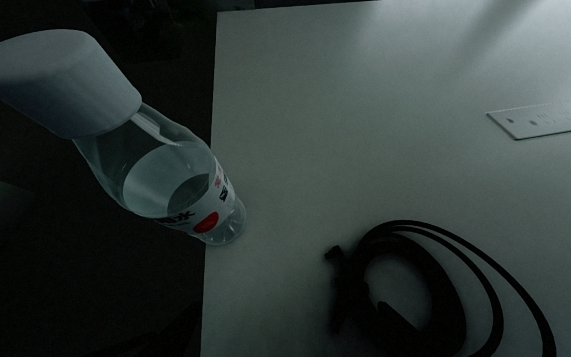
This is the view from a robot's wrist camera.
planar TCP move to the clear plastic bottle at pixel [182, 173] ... 53 mm left / 54 mm up
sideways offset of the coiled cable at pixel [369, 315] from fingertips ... 69 mm right
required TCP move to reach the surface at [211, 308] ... 72 mm left / 82 mm down / 73 mm forward
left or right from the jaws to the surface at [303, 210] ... right
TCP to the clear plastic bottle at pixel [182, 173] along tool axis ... 17 mm
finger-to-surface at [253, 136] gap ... 234 mm
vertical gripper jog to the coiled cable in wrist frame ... 70 mm down
